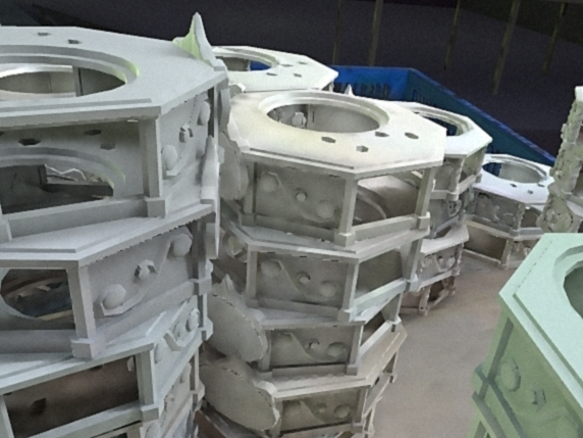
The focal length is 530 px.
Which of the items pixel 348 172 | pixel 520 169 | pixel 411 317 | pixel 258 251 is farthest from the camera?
pixel 520 169

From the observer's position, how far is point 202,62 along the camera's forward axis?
0.199m

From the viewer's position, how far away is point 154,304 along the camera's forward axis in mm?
181

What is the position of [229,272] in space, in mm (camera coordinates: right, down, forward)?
(-30, 26, 264)

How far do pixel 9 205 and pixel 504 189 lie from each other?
40.6 centimetres

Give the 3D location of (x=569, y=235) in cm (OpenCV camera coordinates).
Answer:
(9.8, 0.6, 18.1)

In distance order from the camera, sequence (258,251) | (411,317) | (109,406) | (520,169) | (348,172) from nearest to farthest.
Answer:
(109,406)
(348,172)
(258,251)
(411,317)
(520,169)

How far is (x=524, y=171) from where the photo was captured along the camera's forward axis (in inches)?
22.20

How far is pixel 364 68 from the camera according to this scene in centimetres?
122.9

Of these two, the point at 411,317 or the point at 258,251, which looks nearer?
the point at 258,251

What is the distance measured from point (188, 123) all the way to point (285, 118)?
0.158 meters

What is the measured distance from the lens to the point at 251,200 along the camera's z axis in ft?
0.781

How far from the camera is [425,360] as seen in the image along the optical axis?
0.383 m

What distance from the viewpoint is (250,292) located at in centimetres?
24.6

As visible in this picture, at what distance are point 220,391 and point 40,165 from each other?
138 mm

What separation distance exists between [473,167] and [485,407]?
0.273 meters

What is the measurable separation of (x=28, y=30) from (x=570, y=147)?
1.118 ft

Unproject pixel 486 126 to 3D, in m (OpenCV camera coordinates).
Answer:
(0.352, -0.167, 0.939)

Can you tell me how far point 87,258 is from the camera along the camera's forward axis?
0.492ft

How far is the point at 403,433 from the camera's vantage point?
32.5 centimetres

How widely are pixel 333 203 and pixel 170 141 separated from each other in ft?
0.264
